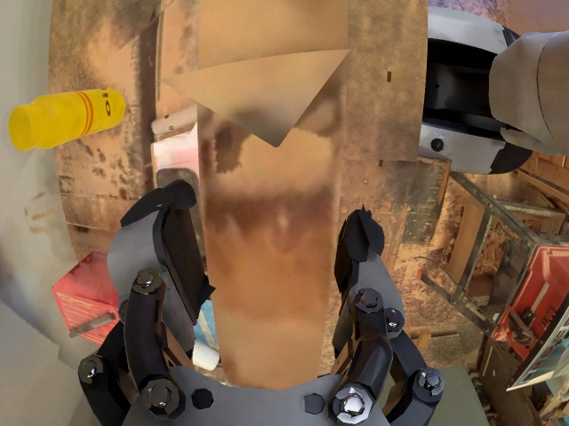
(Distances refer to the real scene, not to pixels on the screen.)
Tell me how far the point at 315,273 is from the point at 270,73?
0.073 m

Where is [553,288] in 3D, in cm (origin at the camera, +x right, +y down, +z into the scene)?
(87.6, 24.8, 62.5)

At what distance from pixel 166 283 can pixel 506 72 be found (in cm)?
59.6

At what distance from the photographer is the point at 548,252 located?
66.6cm

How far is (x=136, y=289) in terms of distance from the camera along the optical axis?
2.74 inches

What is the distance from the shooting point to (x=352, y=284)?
93 millimetres

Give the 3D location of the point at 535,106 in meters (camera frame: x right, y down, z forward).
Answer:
(0.402, -0.171, 0.315)

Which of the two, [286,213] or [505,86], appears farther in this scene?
[505,86]

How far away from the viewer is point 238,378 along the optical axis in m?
0.138

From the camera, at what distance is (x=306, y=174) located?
0.097 meters

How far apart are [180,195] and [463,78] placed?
42.90 inches

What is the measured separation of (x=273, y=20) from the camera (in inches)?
3.33

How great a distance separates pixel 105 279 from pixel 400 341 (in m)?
0.512

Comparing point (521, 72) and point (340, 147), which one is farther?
point (521, 72)

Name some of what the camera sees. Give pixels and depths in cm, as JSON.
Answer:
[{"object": "yellow bottle", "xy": [95, 107], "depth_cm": 32.0}, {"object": "long wooden block", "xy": [264, 108], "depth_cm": 7.5}]

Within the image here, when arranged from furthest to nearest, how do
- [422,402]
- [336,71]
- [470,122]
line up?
[470,122] → [336,71] → [422,402]

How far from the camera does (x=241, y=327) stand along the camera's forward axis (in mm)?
125

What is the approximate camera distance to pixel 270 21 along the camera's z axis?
85 mm
